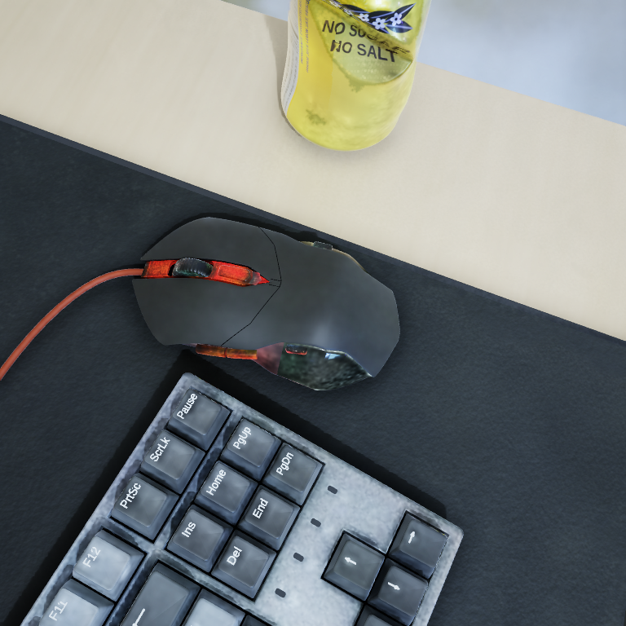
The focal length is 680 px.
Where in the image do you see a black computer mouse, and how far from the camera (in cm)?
(326, 324), 28.1 cm

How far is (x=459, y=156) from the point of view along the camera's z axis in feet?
1.233

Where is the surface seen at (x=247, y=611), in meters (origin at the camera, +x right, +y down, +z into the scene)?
(-0.025, 0.113, 0.256)

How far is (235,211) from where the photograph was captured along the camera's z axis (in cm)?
34.1

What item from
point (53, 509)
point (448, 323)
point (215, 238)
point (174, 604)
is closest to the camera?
point (174, 604)

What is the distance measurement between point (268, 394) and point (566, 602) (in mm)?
153

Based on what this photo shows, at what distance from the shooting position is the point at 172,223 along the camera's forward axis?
0.334 metres

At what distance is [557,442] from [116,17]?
0.330 metres

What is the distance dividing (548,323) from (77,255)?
23.1 cm

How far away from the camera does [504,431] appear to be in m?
0.311

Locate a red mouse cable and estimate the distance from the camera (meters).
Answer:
(34, 331), 0.300 meters

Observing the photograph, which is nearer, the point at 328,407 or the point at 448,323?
the point at 328,407

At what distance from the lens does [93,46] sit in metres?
0.378

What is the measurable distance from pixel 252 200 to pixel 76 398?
0.131 meters

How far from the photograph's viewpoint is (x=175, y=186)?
0.343 meters

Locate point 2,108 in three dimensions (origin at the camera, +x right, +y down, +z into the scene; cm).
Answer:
(-16.2, -10.7, 35.5)

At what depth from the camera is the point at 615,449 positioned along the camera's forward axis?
12.34 inches

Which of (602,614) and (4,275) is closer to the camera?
(602,614)

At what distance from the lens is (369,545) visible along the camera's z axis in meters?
0.267
